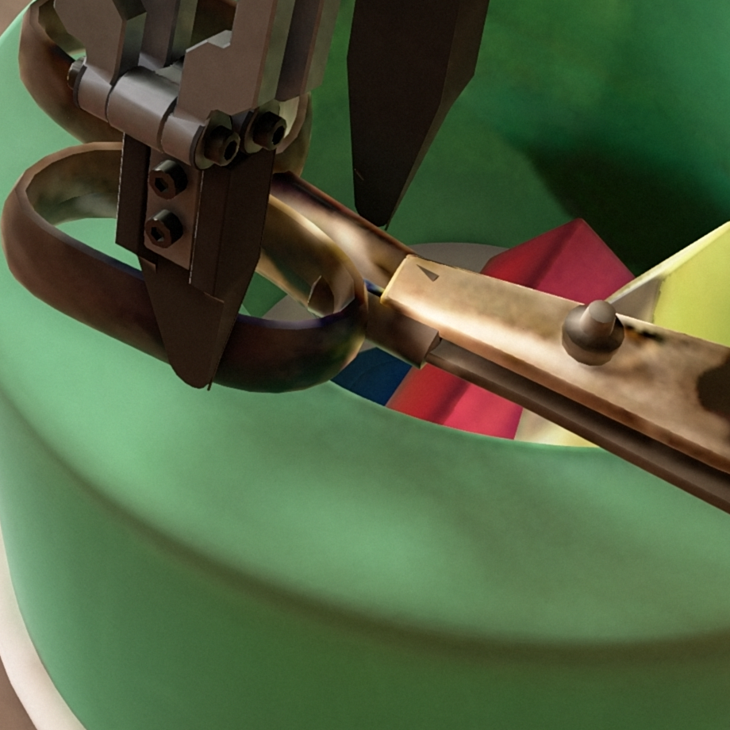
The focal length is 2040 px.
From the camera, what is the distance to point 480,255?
591mm

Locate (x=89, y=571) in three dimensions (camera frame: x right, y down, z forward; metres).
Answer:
(-0.056, 0.042, 0.414)

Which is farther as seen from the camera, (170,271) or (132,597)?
(132,597)

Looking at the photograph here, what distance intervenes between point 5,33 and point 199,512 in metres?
0.127

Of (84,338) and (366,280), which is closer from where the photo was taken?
(366,280)

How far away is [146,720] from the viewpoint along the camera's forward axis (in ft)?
1.502

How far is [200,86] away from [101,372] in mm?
115

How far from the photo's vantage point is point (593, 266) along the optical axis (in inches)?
20.58

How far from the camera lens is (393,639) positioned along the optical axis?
37.4cm

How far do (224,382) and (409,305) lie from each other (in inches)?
1.40

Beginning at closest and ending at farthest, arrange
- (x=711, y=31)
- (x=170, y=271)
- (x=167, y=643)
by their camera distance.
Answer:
(x=170, y=271) → (x=167, y=643) → (x=711, y=31)

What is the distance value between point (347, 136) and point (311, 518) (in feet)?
0.589

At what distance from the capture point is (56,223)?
376 mm

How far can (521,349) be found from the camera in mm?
360

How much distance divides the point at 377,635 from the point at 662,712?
0.215 feet

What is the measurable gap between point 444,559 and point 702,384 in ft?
0.188

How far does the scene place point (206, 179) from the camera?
309mm

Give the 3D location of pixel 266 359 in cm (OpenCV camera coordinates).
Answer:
(-1.7, -0.1, 35.3)

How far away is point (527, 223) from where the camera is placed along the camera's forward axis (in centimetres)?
58.1

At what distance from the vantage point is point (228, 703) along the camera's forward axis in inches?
16.69

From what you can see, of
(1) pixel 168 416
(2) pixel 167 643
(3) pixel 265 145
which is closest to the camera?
(3) pixel 265 145

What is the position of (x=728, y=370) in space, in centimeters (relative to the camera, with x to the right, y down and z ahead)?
(6.6, 0.1, 36.9)
